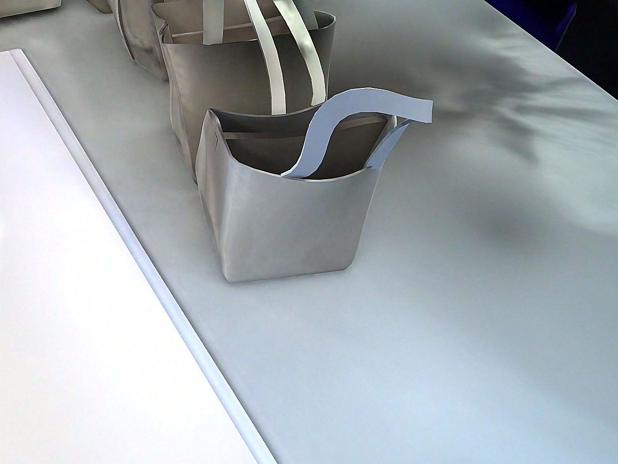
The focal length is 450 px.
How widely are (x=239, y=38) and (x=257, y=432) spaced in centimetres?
53.5

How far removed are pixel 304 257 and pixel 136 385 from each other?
265mm

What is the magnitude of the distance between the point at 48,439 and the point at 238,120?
0.416 m

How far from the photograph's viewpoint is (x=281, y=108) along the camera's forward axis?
53.0cm

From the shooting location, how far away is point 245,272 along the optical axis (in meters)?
0.623

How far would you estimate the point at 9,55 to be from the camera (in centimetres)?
79.6

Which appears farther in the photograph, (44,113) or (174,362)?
(44,113)

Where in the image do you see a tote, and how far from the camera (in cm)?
(276, 178), 45.2 cm

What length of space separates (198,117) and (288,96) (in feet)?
0.426

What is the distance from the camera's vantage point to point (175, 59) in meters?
0.557

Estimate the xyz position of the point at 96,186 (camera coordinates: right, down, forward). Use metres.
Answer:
(-0.327, -0.070, 0.690)

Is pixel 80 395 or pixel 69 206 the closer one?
pixel 80 395

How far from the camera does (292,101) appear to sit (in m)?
0.647

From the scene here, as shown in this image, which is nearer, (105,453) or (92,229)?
(105,453)

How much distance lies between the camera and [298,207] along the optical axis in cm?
49.3

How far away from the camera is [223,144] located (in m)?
0.464

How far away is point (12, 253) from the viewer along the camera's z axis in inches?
23.66

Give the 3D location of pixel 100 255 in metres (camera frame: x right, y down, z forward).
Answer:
(-0.290, 0.033, 0.622)
